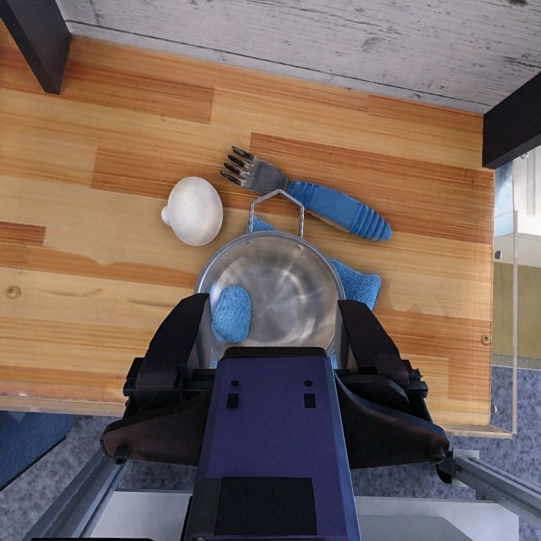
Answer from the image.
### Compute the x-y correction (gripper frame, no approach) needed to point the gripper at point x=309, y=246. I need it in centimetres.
The alignment correction needed for point x=309, y=246 in the tool frame is 2.5 centimetres right and 1.2 centimetres down.

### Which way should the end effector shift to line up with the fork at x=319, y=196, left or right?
I'd say right.

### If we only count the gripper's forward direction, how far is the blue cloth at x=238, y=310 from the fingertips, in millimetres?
It's 87 millimetres.

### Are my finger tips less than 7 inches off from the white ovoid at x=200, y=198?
yes

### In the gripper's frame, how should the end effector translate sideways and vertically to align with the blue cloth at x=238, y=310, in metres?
The gripper should go 0.023 metres left and 0.055 metres down.

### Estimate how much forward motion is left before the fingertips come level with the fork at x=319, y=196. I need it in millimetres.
About 141 millimetres along the axis.

